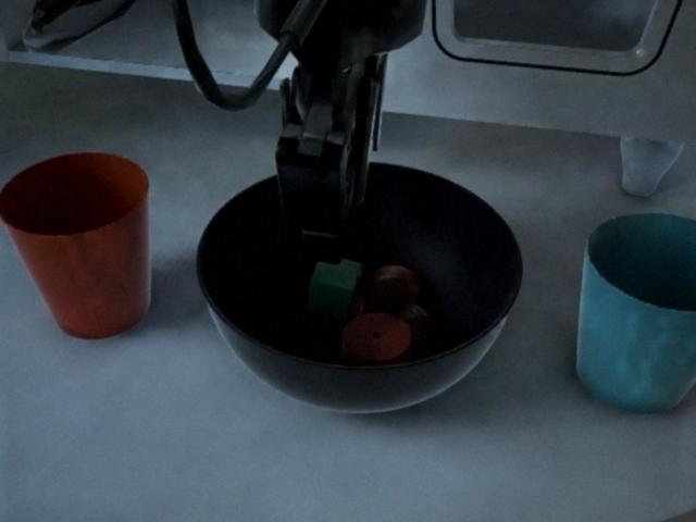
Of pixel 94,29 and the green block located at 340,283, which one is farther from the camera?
The green block located at 340,283
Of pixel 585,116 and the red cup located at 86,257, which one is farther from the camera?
Pixel 585,116
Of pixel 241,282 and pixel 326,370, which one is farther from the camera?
Pixel 241,282
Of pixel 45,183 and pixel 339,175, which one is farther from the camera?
Pixel 45,183
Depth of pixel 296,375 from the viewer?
367 mm
